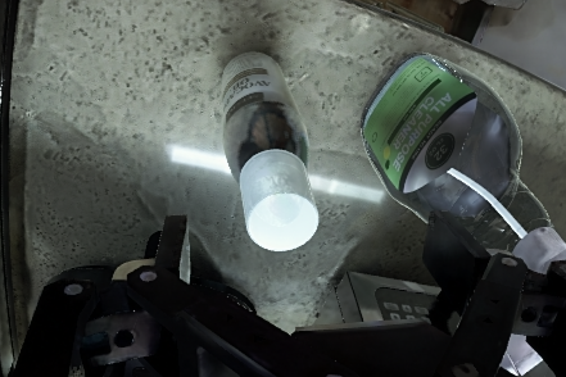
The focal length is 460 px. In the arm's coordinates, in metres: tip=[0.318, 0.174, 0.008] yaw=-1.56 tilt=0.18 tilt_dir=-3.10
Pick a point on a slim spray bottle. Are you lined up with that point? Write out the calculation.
Slim spray bottle: pixel (249, 118)
Going straight down, the gripper lands at: (279, 129)
Gap right in the picture: about -0.015 m
Gap up in the picture: about 0.000 m
Picture right, in the arm's axes = (cos(yaw), sin(yaw)) = (cos(-1.56), sin(-1.56)) = (0.011, -1.000)
Picture up, in the arm's axes = (-sin(yaw), cos(yaw)) = (1.000, 0.011)
Move = gap right * picture right + gap up * picture up = -0.015 * (0.011, -1.000) + 0.000 * (1.000, 0.011) = (0.000, 0.015) m
Goal = tip + move = (0.318, 0.174) + (0.000, 0.015) = (0.318, 0.189) m
Length of the move = sqrt(0.000^2 + 0.015^2) = 0.015 m
Lined up (within 0.02 m)? 0.015 < 0.02, so yes
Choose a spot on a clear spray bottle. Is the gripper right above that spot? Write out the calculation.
Clear spray bottle: pixel (454, 123)
Going straight down, the gripper lands at: (279, 129)
Gap right in the picture: about 0.123 m
Gap up in the picture: about -0.008 m
Picture right, in the arm's axes = (cos(yaw), sin(yaw)) = (cos(-1.56), sin(-1.56)) = (0.011, -1.000)
Picture up, in the arm's axes = (-sin(yaw), cos(yaw)) = (1.000, 0.011)
Move = gap right * picture right + gap up * picture up = 0.123 * (0.011, -1.000) + (-0.008) * (1.000, 0.011) = (-0.007, -0.123) m
Goal = tip + move = (0.318, 0.174) + (-0.007, -0.123) = (0.311, 0.051) m
Length of the move = sqrt((-0.007)^2 + (-0.123)^2) = 0.123 m
Lined up (within 0.02 m)? 0.123 >= 0.02, so no
